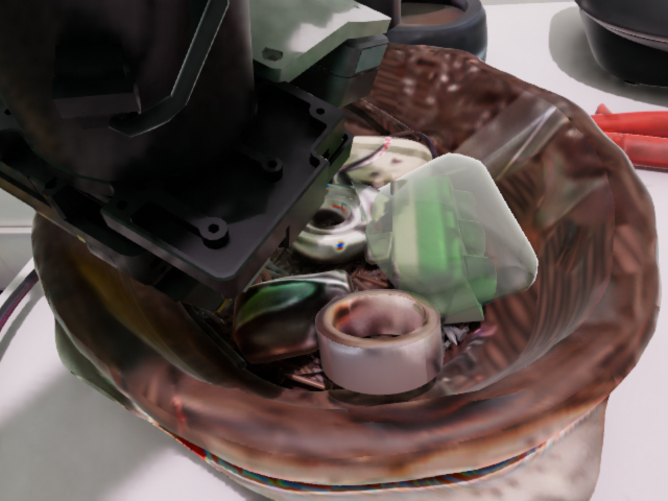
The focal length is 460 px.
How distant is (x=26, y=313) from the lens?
23.4cm

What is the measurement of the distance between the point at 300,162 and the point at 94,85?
5.3cm

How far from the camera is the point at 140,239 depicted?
0.10 metres

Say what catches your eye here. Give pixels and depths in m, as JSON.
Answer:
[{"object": "translucent green packet", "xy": [468, 227], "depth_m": 0.169}, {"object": "long black cord", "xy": [18, 294], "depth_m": 0.226}, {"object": "brown tape roll", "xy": [361, 314], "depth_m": 0.176}]

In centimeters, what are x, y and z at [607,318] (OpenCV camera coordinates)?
(7.0, 1.8, 11.7)

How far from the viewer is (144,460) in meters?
0.17

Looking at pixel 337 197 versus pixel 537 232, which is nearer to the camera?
pixel 537 232

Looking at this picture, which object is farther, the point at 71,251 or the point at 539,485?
the point at 71,251

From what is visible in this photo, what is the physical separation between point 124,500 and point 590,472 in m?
0.15

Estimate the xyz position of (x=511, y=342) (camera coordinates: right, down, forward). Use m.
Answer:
(0.065, 0.034, 0.167)

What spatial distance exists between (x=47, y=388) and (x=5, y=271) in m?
1.03

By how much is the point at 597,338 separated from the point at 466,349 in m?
0.07

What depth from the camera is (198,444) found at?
0.357 feet

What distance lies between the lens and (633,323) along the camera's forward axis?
0.12 metres

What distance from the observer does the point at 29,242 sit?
95.0cm

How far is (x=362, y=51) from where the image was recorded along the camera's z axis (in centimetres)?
15.8

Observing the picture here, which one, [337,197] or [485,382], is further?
[337,197]

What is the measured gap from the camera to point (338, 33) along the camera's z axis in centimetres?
13.8
